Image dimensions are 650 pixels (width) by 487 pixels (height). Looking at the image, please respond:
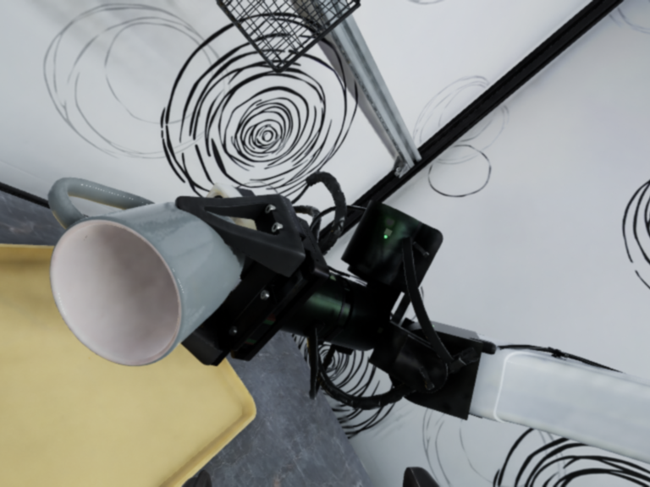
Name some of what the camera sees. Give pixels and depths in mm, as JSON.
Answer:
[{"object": "black wire basket", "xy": [338, 21], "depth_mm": 326}, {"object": "gray mug", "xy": [140, 254], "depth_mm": 267}]

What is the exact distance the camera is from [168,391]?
0.419 m

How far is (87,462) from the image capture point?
30.0 centimetres

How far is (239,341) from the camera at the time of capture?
0.280 m

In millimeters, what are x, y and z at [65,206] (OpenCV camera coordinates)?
(-138, -20, 209)

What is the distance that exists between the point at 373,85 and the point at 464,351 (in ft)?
1.522

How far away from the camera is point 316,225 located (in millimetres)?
369

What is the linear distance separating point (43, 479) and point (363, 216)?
0.302 meters

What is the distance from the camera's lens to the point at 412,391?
29.9 cm

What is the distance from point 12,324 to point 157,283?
0.159 m

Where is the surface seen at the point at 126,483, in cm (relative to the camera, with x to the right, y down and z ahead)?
(-15.8, 19.1, 31.4)

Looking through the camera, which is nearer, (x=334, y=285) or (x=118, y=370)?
(x=334, y=285)

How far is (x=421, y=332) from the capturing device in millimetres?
307

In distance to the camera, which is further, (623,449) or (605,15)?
(605,15)

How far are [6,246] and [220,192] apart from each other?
0.208 meters

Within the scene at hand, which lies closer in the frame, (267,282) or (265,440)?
(267,282)

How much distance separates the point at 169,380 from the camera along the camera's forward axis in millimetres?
431

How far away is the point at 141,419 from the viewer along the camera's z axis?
0.367m
